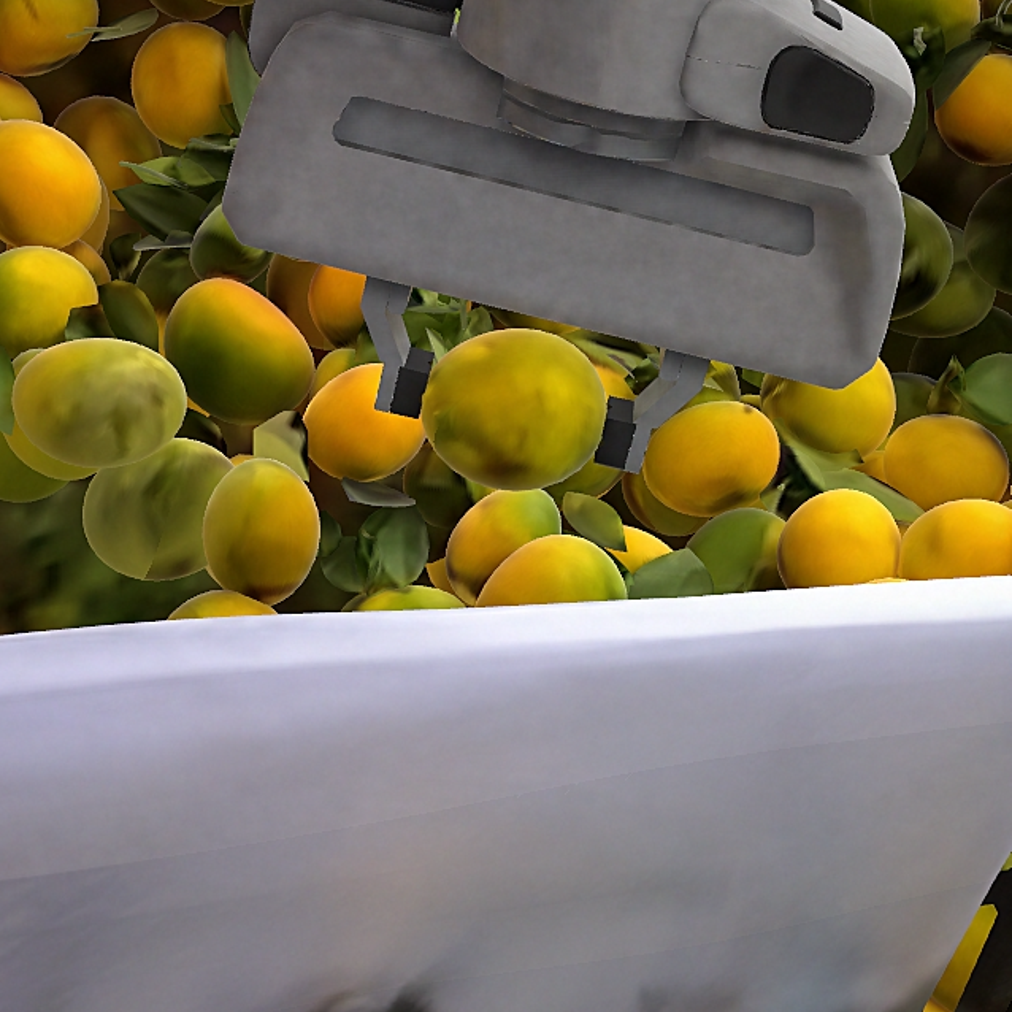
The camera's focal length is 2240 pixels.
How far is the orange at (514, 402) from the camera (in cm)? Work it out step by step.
Physical size ≈ 5.1 cm
Edges: (505, 489), (523, 328)
Size in pixels = sqrt((523 - 505)^2 + (489 - 328)^2) = 162 px
Distance from the camera = focal length * physical size / size in pixels = 2240 * 5.1 / 162 = 70.5 cm
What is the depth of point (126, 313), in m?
0.947
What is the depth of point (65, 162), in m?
1.012
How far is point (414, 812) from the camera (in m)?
0.493
